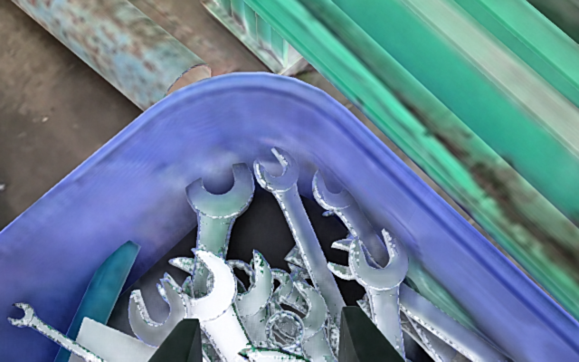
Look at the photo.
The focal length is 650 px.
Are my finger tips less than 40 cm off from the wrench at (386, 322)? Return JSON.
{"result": true}

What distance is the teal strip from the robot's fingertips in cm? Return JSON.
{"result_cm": 25.9}

